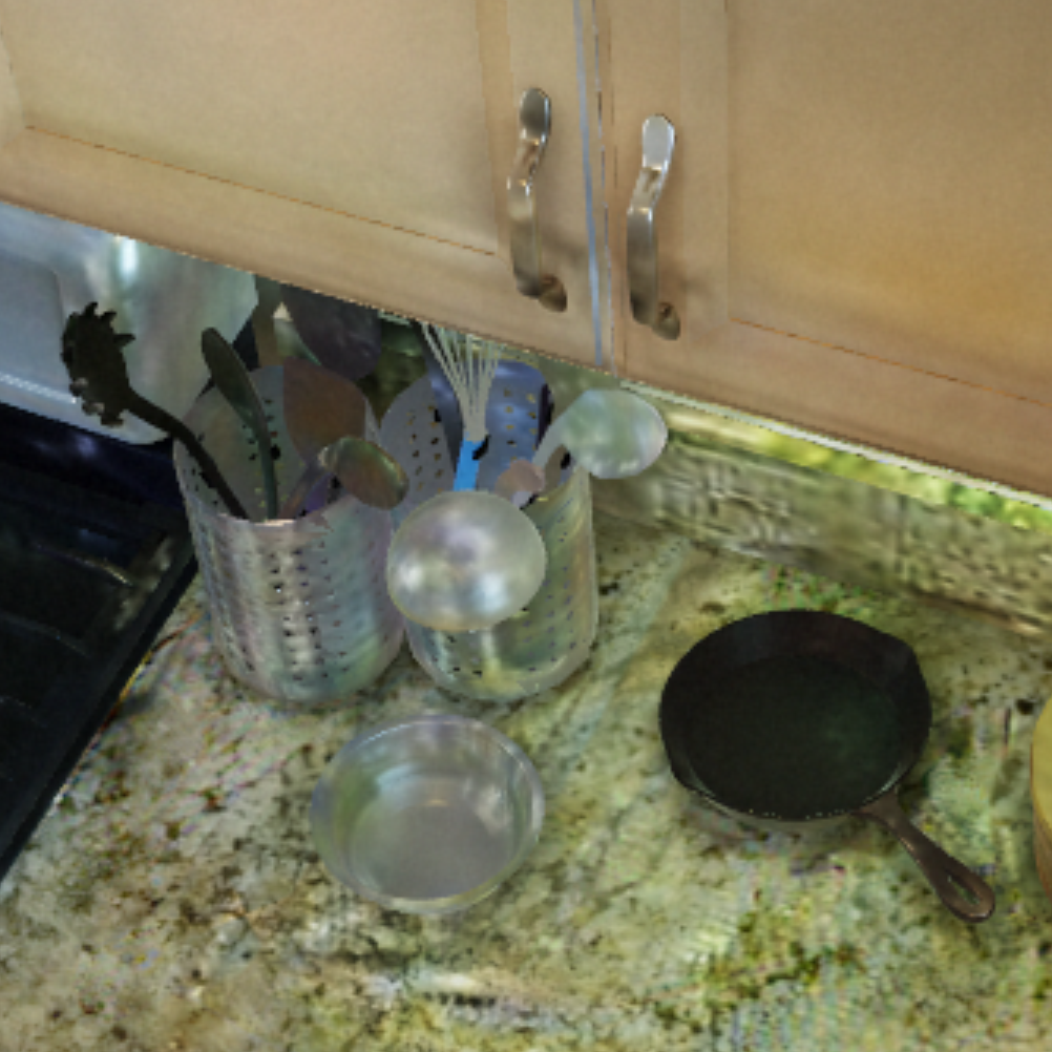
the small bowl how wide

0.14 meters.

